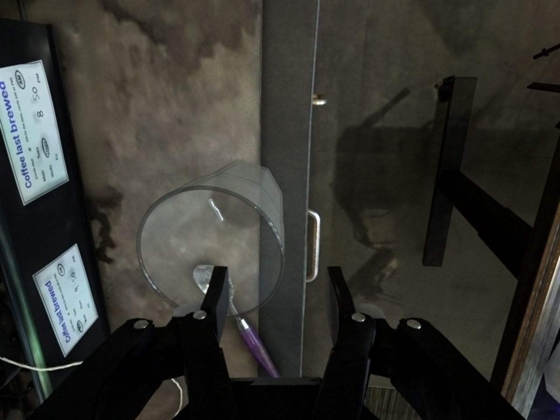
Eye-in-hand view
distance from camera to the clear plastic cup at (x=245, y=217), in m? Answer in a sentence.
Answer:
The camera depth at the clear plastic cup at (x=245, y=217) is 0.340 m.
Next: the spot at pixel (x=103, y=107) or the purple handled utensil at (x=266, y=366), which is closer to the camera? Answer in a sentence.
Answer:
Looking at the spot at pixel (x=103, y=107) and the purple handled utensil at (x=266, y=366), the camera sits closer to the spot at pixel (x=103, y=107).
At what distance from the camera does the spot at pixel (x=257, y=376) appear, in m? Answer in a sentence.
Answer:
The spot at pixel (x=257, y=376) lies at roughly 0.417 m from the camera.
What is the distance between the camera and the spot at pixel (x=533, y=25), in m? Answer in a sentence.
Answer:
The z-distance from the camera to the spot at pixel (x=533, y=25) is 0.997 m.
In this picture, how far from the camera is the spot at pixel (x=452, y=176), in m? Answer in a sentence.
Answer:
From the viewpoint of this photo, the spot at pixel (x=452, y=176) is 1.021 m away.
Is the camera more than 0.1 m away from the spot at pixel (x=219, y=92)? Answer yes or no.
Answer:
yes
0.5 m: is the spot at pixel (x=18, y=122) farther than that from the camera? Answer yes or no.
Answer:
no
